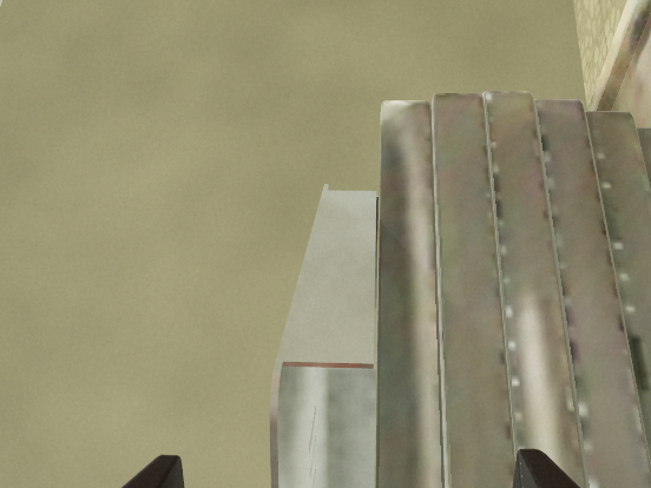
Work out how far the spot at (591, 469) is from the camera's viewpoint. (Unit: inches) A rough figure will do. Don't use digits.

six inches

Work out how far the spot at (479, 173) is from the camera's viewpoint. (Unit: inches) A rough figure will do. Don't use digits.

seven inches

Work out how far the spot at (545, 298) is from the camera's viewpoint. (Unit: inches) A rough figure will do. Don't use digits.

seven inches

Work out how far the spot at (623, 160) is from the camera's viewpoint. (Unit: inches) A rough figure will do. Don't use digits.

eight inches

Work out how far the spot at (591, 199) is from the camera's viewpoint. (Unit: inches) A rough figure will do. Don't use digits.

seven inches

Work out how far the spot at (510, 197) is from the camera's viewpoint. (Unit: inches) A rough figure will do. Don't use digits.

seven inches

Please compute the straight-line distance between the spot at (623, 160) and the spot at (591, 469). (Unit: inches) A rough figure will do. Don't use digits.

three inches

